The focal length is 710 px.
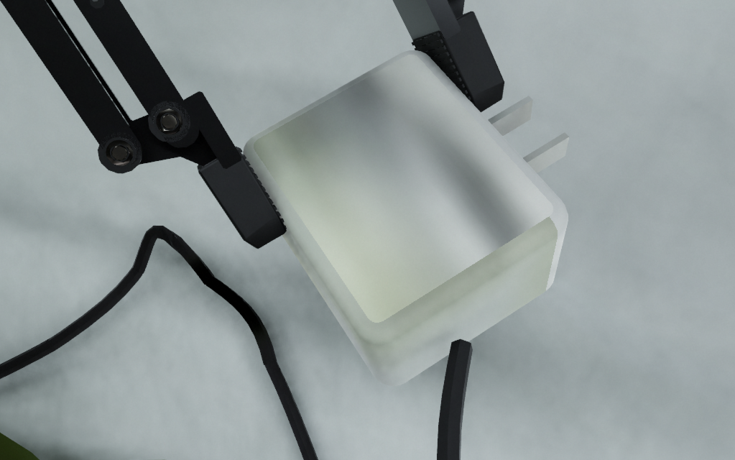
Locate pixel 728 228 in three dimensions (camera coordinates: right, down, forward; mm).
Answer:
(123, -1, 239)

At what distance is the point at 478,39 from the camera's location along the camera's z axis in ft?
0.468

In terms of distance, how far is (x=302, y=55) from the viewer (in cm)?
28.8

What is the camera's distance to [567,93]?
0.881ft

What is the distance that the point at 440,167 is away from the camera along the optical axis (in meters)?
0.136

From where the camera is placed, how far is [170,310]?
246 mm

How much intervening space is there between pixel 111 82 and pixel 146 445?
0.148 m

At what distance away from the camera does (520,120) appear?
0.161 metres

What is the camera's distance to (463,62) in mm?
143

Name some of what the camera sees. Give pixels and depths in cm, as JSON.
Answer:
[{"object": "small white charger", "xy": [407, 237], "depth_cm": 13.0}, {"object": "black cable", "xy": [150, 241], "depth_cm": 23.2}]

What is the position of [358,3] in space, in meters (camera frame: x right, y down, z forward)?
(-0.004, -0.094, 0.297)

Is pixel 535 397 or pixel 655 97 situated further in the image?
pixel 655 97

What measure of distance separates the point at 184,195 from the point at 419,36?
0.463 ft

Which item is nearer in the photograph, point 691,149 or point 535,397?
point 535,397

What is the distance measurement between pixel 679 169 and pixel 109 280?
0.677ft

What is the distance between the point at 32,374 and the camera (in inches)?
9.51

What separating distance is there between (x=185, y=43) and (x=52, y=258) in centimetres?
10.2

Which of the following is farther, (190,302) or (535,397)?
(190,302)
